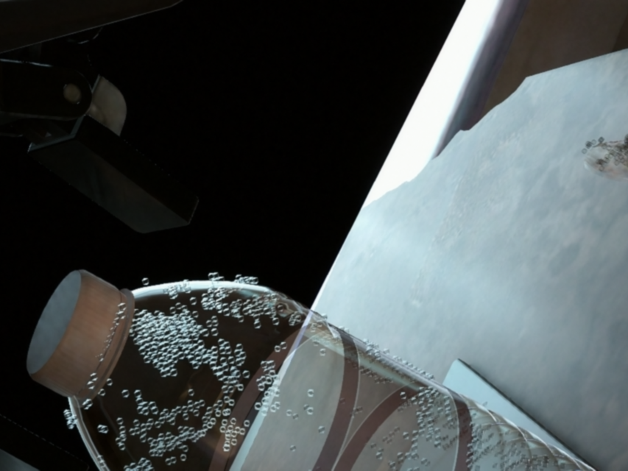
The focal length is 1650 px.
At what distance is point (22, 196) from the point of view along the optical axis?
47.1 cm

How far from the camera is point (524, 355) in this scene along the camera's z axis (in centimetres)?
59.7

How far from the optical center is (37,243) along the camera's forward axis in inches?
18.64

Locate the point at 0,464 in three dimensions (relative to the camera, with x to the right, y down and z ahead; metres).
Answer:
(-0.070, 0.051, 0.368)

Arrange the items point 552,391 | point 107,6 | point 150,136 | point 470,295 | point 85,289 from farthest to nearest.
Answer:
point 470,295 > point 552,391 > point 150,136 > point 85,289 > point 107,6

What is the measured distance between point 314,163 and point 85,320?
0.154 meters

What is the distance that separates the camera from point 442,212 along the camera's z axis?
2.345ft

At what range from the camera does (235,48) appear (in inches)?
19.66

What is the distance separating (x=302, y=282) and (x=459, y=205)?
0.204 meters

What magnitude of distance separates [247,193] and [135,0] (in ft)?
1.095

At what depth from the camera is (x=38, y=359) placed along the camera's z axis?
1.254ft

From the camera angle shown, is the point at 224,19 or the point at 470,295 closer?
the point at 224,19

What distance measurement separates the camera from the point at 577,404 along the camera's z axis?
553mm

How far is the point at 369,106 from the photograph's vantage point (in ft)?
1.711

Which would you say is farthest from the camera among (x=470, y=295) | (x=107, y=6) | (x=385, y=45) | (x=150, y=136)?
(x=470, y=295)

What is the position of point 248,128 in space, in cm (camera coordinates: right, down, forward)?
(-2.0, -3.3, 50.2)

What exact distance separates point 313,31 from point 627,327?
14.6 cm

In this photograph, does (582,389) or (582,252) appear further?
(582,252)

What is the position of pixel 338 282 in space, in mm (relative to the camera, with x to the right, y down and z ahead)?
(11, 22, 771)

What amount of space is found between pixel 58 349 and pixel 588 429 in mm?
226

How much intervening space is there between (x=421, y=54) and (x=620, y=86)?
0.452 feet

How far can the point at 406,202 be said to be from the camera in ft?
2.467

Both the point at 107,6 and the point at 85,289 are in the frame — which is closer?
the point at 107,6
